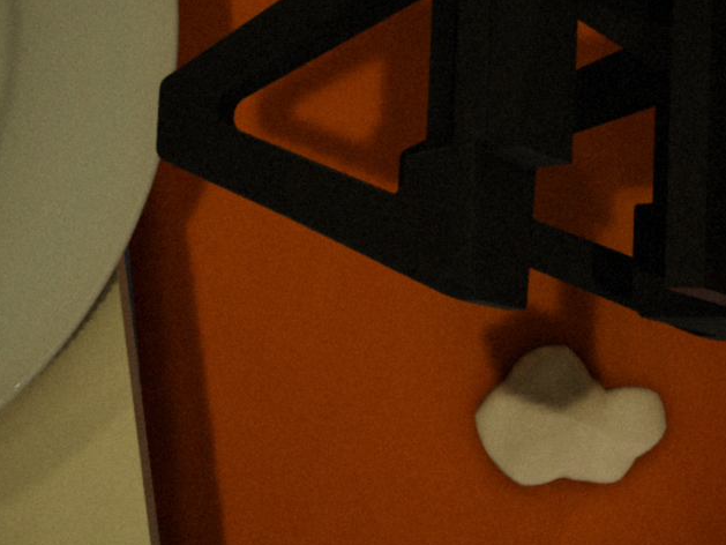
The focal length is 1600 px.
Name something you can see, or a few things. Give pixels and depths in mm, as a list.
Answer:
- crumpled white tissue (554, 431): 708 mm

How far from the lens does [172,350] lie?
729mm

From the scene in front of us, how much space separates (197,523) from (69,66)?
33.2 cm

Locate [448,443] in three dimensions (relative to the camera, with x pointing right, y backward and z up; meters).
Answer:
(0.038, -0.716, -0.077)

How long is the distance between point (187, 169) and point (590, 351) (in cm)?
47.4

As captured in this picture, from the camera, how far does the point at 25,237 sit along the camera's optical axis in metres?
0.42

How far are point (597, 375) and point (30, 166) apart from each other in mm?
367

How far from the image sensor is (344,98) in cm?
73.4

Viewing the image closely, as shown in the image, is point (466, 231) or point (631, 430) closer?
point (466, 231)

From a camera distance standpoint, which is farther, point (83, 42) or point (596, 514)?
point (596, 514)

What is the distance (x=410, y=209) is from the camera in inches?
9.25

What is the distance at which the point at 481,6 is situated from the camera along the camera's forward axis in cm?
22.9

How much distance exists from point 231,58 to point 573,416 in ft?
1.51

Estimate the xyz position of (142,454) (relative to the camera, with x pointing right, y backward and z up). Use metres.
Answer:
(-0.062, -0.453, -0.051)

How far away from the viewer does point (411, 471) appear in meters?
0.71

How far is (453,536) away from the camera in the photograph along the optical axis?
2.322 ft

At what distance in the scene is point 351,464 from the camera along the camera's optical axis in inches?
28.09

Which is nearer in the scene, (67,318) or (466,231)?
(466,231)
